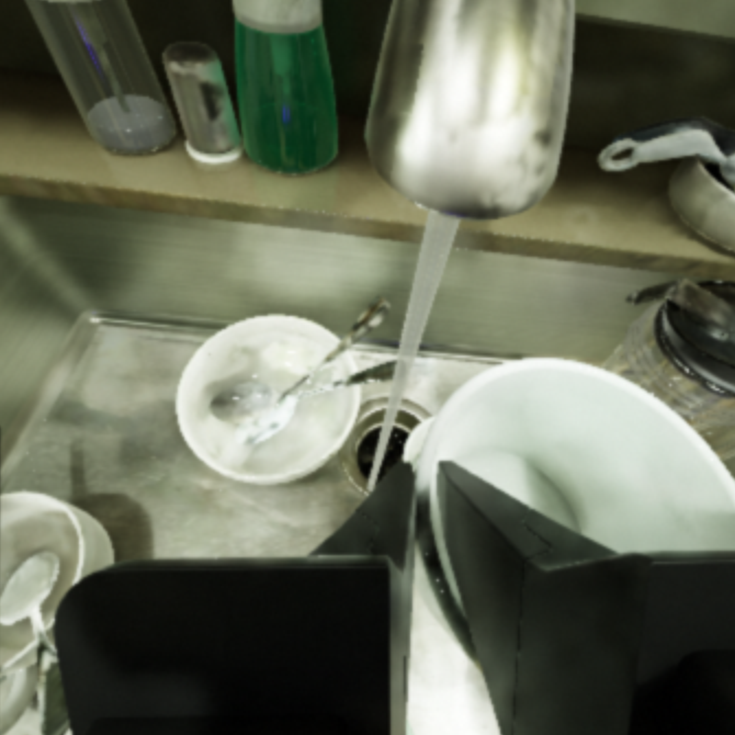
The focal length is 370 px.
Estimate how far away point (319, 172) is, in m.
0.324
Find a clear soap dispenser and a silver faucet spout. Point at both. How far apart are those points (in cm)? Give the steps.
Clear soap dispenser: pixel (95, 77), depth ≈ 26.3 cm
Silver faucet spout: pixel (459, 53), depth ≈ 7.6 cm
Gap in the image plane ≈ 25.8 cm
Depth gap = 26.3 − 7.6 = 18.7 cm
Straight-line distance = √(gap in the image plane² + depth gap²) = √(25.8² + 18.7²) = 31.9 cm
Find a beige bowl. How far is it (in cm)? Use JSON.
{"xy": [692, 205], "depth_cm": 31.6}
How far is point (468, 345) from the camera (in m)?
0.447
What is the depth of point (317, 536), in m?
0.346
